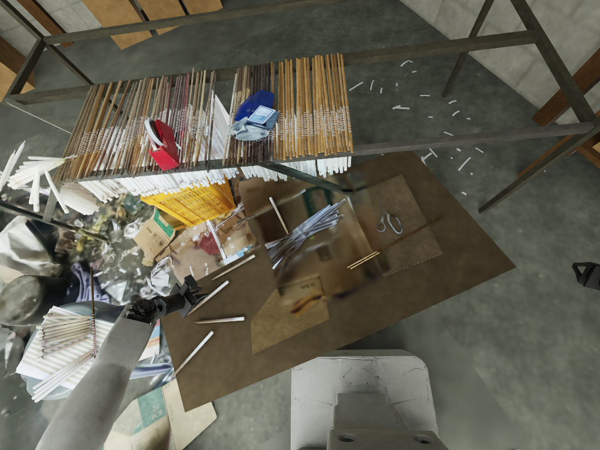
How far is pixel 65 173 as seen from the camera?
2.946 feet

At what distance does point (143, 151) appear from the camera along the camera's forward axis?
89.0 centimetres

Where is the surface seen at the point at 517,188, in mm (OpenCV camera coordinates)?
(954, -161, 1006)

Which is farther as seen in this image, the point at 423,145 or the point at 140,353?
the point at 423,145

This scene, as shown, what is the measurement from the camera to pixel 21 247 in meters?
1.488

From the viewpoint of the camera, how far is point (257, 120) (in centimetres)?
83.9

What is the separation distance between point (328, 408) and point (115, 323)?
73.0 cm

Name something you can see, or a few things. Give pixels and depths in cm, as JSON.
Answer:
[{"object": "dark grey cylinder", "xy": [43, 290], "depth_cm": 132.8}, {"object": "white sack", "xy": [22, 244], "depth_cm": 149.4}, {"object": "thin long sticks", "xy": [118, 147], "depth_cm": 94.3}, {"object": "dark grey rack", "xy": [584, 133], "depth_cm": 70.6}]

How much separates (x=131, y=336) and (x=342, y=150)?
2.573 ft

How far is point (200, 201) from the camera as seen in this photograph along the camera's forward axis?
4.308ft

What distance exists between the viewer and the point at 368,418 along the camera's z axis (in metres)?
0.612

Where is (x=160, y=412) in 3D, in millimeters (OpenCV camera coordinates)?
(-638, 861, 1147)

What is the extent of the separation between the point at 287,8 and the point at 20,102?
4.087ft

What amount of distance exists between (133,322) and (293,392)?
595mm

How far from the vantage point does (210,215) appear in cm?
145.4

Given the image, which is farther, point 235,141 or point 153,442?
point 153,442

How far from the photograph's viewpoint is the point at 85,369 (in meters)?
0.863

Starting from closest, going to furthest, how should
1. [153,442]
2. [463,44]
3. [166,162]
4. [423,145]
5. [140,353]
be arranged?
[140,353] → [423,145] → [166,162] → [463,44] → [153,442]
